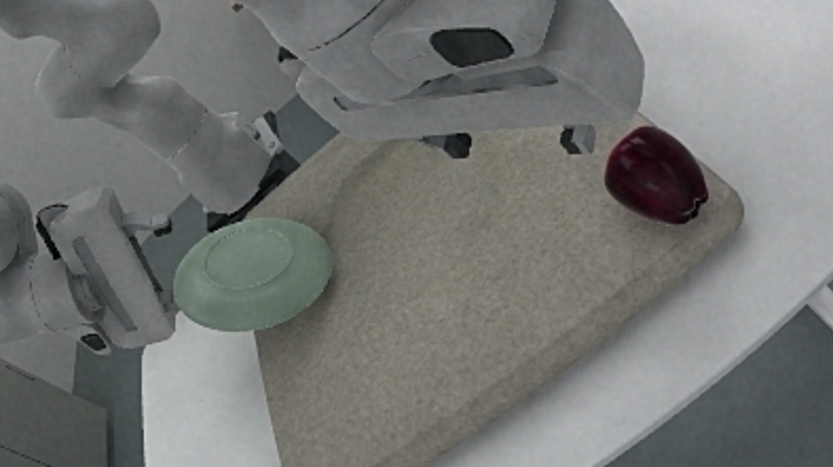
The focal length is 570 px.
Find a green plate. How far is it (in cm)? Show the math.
Position in the image: (246, 258)
Opposite edges: (175, 300), (329, 249)
Apparent size = sqrt((329 - 175)^2 + (300 - 249)^2) = 162 px
Actual size: about 17.7 cm
Distance from the camera = focal length * actual size / apparent size = 570 * 17.7 / 162 = 62.3 cm
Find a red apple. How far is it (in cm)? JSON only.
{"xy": [662, 180], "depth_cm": 37.9}
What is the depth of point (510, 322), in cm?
45.3
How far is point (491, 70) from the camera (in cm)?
24.1
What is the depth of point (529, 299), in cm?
45.4
